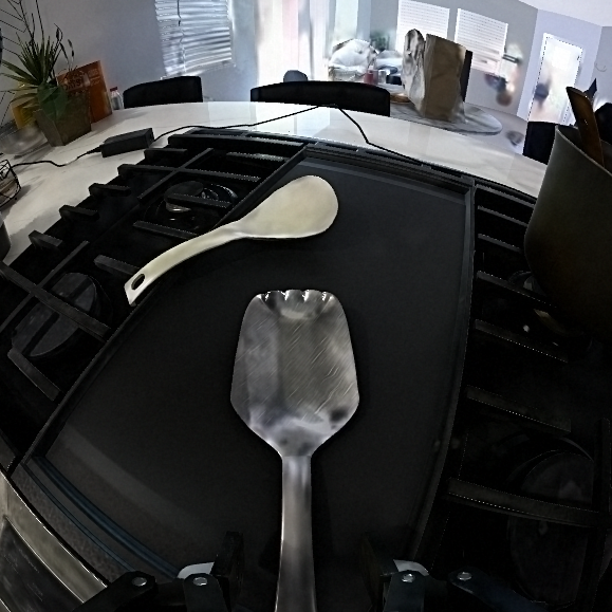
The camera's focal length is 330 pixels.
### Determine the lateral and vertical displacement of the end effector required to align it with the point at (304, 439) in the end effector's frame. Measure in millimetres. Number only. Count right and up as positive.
(2, 45)

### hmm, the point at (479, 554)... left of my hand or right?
right

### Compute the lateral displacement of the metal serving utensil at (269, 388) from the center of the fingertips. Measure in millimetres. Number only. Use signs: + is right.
-19

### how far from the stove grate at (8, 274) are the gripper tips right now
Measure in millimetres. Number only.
382

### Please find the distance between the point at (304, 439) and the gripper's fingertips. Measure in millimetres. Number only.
58

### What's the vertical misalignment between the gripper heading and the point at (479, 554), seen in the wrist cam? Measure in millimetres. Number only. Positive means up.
-50

